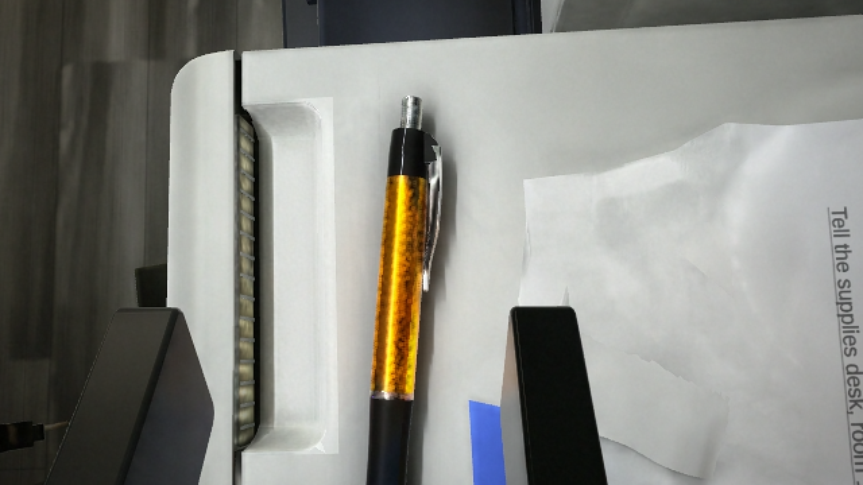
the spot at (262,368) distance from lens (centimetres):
24.1
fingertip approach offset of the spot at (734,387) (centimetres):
7.0
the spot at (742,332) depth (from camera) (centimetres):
21.5
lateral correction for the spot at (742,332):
right
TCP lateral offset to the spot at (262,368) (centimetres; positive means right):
-4.4
